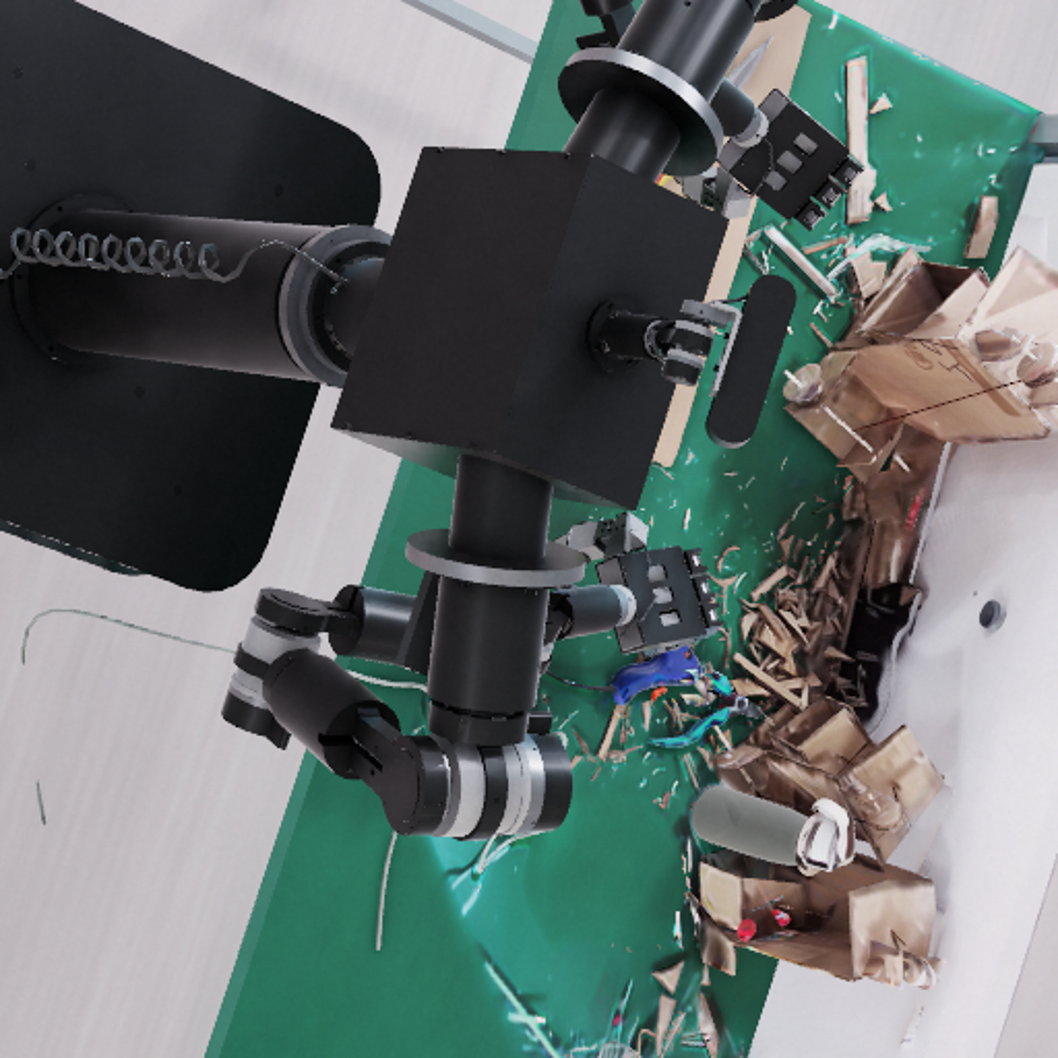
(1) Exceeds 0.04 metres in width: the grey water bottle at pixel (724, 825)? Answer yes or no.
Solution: Yes
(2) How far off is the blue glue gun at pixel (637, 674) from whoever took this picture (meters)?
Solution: Approx. 4.55 metres
